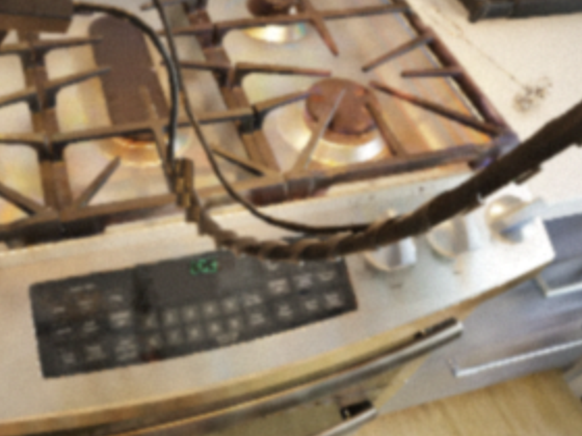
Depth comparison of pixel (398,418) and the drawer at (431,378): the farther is pixel (398,418).
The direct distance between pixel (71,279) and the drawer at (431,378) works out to 95.0 cm.
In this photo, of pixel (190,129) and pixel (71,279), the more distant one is pixel (190,129).
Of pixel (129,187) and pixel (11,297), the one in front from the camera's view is pixel (11,297).
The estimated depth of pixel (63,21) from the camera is 31.3 cm.
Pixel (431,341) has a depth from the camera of 71.5 cm.
